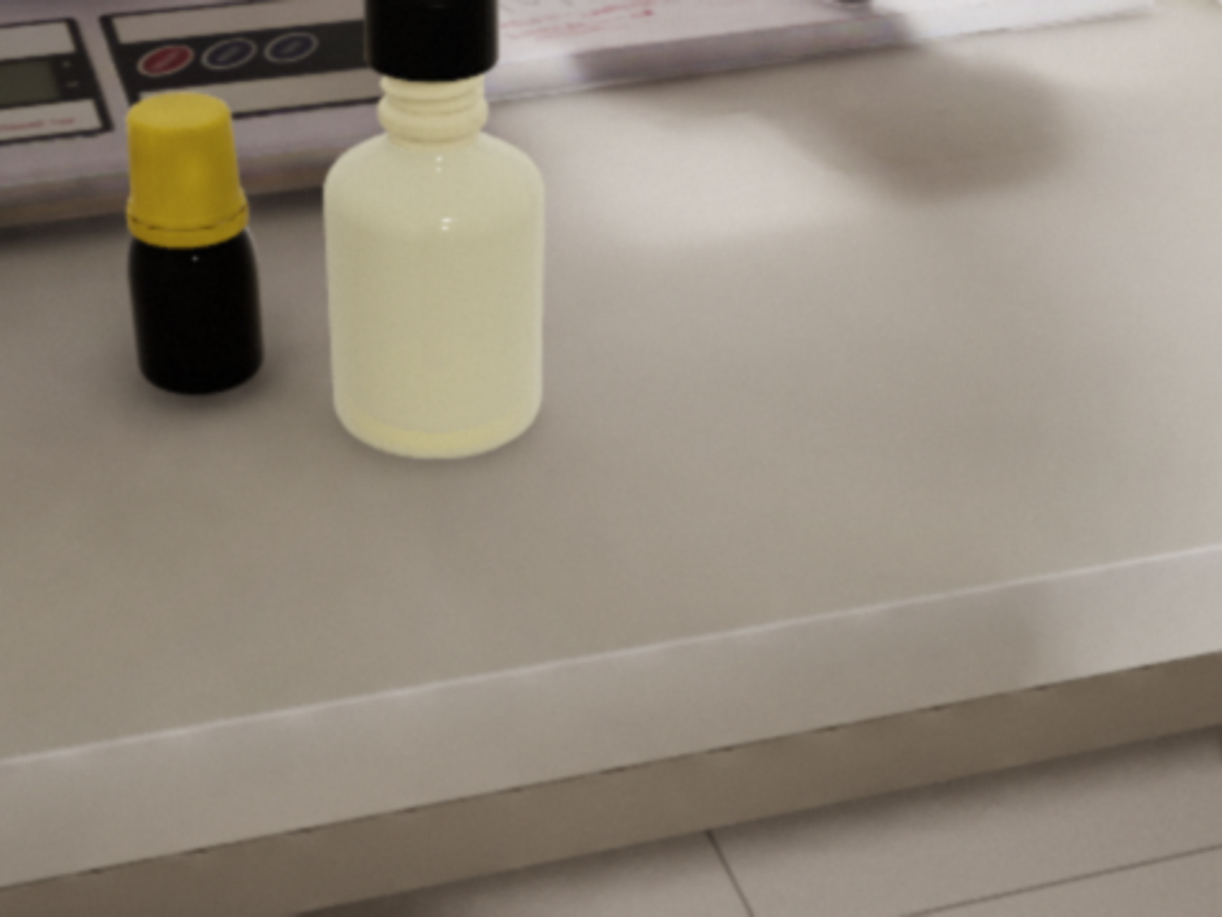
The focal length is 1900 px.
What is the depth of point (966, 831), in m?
1.32
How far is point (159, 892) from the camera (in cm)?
120.6
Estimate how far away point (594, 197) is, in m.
0.45
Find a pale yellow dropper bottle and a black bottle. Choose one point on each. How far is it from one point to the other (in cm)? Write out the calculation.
Pale yellow dropper bottle: at (400, 210), depth ~ 32.7 cm
Black bottle: at (210, 281), depth ~ 35.8 cm
Offset in the image plane ~ 3.9 cm
Depth offset = 35.8 - 32.7 = 3.1 cm
Distance = sqrt(offset in the image plane**2 + depth offset**2) = sqrt(3.9**2 + 3.1**2) = 5.0 cm
